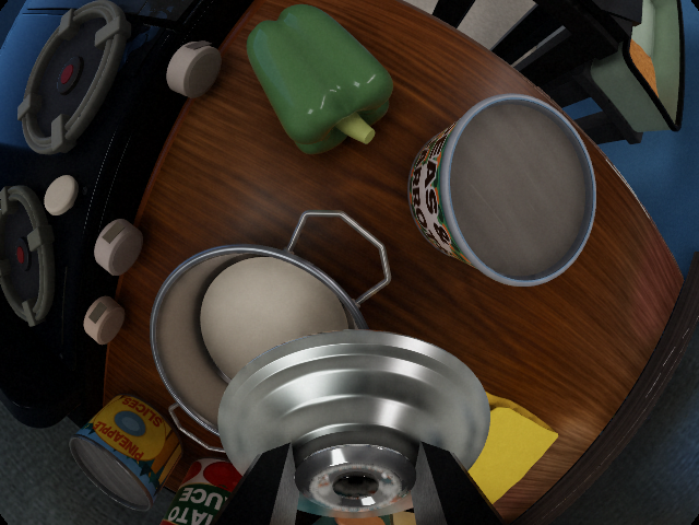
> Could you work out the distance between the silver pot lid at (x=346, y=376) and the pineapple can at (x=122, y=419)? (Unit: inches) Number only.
6.5
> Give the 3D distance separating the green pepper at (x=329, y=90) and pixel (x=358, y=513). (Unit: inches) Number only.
6.1
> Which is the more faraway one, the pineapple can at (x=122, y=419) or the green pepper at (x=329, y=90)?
pineapple can
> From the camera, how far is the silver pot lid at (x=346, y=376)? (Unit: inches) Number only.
2.8
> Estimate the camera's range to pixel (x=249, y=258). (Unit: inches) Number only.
5.3
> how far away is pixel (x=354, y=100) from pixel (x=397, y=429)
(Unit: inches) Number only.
4.0
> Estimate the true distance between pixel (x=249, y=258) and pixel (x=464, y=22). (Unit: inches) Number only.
41.7
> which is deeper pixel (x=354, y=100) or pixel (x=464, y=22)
pixel (x=464, y=22)
